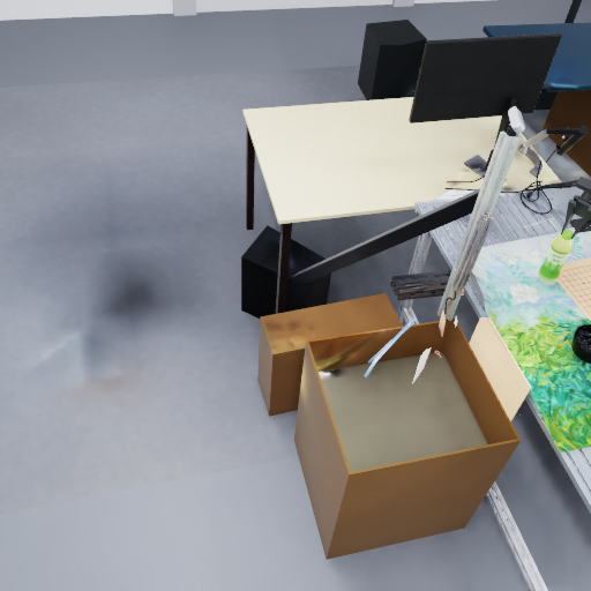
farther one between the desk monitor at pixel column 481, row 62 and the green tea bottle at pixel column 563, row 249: desk monitor
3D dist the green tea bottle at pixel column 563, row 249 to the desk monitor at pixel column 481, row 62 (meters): 0.79
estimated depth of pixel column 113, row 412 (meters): 2.56
